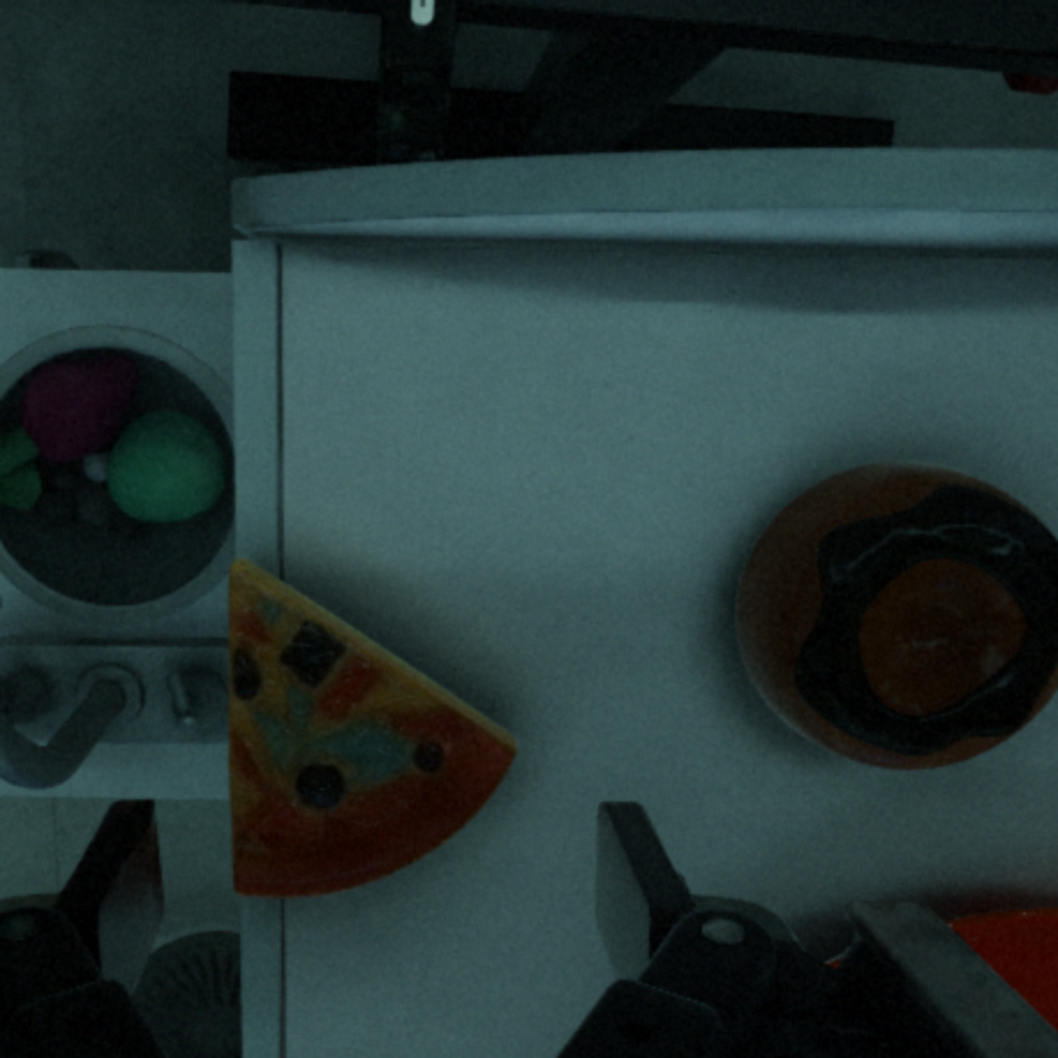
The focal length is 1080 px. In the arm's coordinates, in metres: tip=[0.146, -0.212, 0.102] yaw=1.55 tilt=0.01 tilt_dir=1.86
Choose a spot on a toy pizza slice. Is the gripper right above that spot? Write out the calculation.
Toy pizza slice: at (359, 784)
Going straight down, the gripper lands at: (381, 768)
Gap right in the picture ≈ -0.004 m
Gap up in the picture ≈ -0.004 m
Picture right, in the arm's axes = (cos(yaw), sin(yaw)) = (cos(1.55), sin(1.55)) = (0.021, 1.000)
Picture up, in the arm's axes = (-sin(yaw), cos(yaw)) = (-1.000, 0.021)
Move = gap right × picture right + gap up × picture up = -0.004 × (0.021, 1.000) + (-0.004) × (-1.000, 0.021) = (0.004, -0.004) m
New position = tip + move = (0.146, -0.212) + (0.004, -0.004) = (0.150, -0.216) m
Distance to move = √(0.004² + (-0.004)²) = 0.006 m
Lined up (within 0.02 m)? 0.006 < 0.02, so yes
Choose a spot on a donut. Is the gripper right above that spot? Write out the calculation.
Donut: at (874, 666)
Going straight down, the gripper lands at: (381, 768)
Gap right in the picture ≈ 0.093 m
Gap up in the picture ≈ 0.022 m
Picture right, in the arm's axes = (cos(yaw), sin(yaw)) = (cos(1.55), sin(1.55)) = (0.021, 1.000)
Picture up, in the arm's axes = (-sin(yaw), cos(yaw)) = (-1.000, 0.021)
Move = gap right × picture right + gap up × picture up = 0.093 × (0.021, 1.000) + 0.022 × (-1.000, 0.021) = (-0.020, 0.093) m
New position = tip + move = (0.146, -0.212) + (-0.020, 0.093) = (0.126, -0.119) m
Distance to move = √((-0.020)² + 0.093²) = 0.095 m
Lined up (within 0.02 m)? 0.095 ≥ 0.02, so no
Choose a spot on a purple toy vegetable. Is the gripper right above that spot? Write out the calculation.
Purple toy vegetable: at (98, 398)
Going straight down, the gripper lands at: (381, 768)
Gap right in the picture ≈ -0.156 m
Gap up in the picture ≈ 0.052 m
Picture right, in the arm's axes = (cos(yaw), sin(yaw)) = (cos(1.55), sin(1.55)) = (0.021, 1.000)
Picture up, in the arm's axes = (-sin(yaw), cos(yaw)) = (-1.000, 0.021)
Move = gap right × picture right + gap up × picture up = -0.156 × (0.021, 1.000) + 0.052 × (-1.000, 0.021) = (-0.055, -0.155) m
New position = tip + move = (0.146, -0.212) + (-0.055, -0.155) = (0.091, -0.367) m
Distance to move = √((-0.055)² + (-0.155)²) = 0.164 m
Lined up (within 0.02 m)? 0.164 ≥ 0.02, so no
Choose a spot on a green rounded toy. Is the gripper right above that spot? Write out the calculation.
Green rounded toy: at (160, 472)
Going straight down, the gripper lands at: (381, 768)
Gap right in the picture ≈ -0.123 m
Gap up in the picture ≈ 0.011 m
Picture right, in the arm's axes = (cos(yaw), sin(yaw)) = (cos(1.55), sin(1.55)) = (0.021, 1.000)
Picture up, in the arm's axes = (-sin(yaw), cos(yaw)) = (-1.000, 0.021)
Move = gap right × picture right + gap up × picture up = -0.123 × (0.021, 1.000) + 0.011 × (-1.000, 0.021) = (-0.014, -0.123) m
New position = tip + move = (0.146, -0.212) + (-0.014, -0.123) = (0.132, -0.335) m
Distance to move = √((-0.014)² + (-0.123)²) = 0.124 m
Lined up (within 0.02 m)? 0.124 ≥ 0.02, so no
